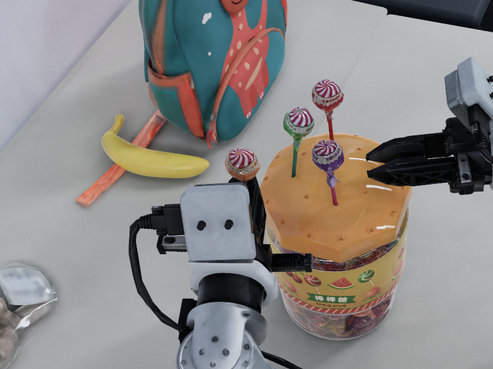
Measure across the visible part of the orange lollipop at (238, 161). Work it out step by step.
Physical size ≈ 2.8 cm
Endpoints: (226, 154), (257, 172)
Size in the image = √((257 - 226)² + (172 - 154)²) = 36 px
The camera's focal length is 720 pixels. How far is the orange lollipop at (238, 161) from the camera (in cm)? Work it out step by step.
Depth = focal length × physical size / size in the image = 720 × 2.8 / 36 = 56.0 cm
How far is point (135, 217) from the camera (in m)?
0.96
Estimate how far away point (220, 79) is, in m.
0.96
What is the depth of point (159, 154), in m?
0.97
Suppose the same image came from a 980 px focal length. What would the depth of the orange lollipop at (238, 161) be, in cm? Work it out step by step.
Depth = focal length × physical size / size in the image = 980 × 2.8 / 36 = 76.2 cm
